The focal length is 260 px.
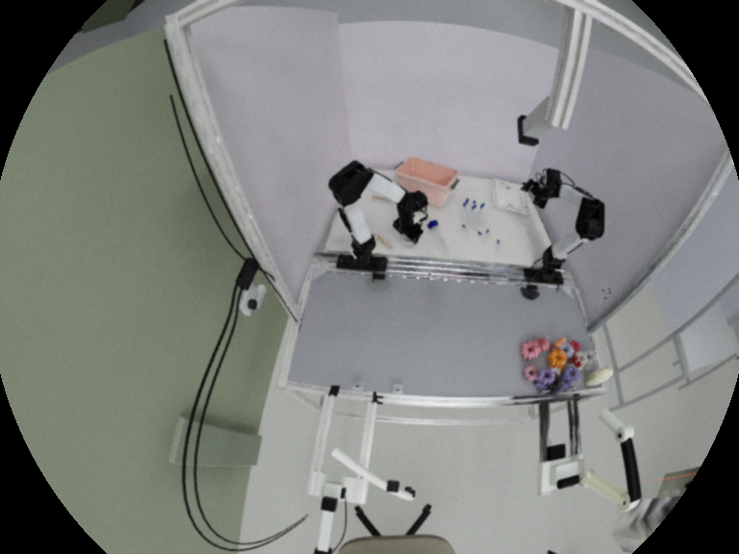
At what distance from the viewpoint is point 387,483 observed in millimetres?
478

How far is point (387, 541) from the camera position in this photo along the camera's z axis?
0.635m

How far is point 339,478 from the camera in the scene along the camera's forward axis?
599 millimetres

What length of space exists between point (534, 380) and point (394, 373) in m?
0.498

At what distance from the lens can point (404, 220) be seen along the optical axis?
0.991m

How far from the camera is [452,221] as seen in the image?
3.996 feet

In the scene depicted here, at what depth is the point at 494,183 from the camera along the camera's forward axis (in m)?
1.423

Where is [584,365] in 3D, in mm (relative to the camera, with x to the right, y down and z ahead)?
(774, 317, 688)

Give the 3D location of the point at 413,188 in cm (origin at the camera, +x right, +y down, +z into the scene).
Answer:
(22.2, -44.7, 127.5)

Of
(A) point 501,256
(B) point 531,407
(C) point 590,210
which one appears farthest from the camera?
(B) point 531,407

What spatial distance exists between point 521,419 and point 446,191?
1.314 meters

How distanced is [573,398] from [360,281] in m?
0.929

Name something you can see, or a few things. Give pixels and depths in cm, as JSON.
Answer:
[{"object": "white box lid", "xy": [507, 196], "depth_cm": 133.5}]

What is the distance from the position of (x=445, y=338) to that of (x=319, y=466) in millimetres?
588

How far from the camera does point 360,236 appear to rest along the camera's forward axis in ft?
2.976

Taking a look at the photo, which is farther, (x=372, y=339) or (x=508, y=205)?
(x=508, y=205)

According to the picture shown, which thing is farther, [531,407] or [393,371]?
[531,407]

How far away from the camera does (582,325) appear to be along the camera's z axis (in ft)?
2.736
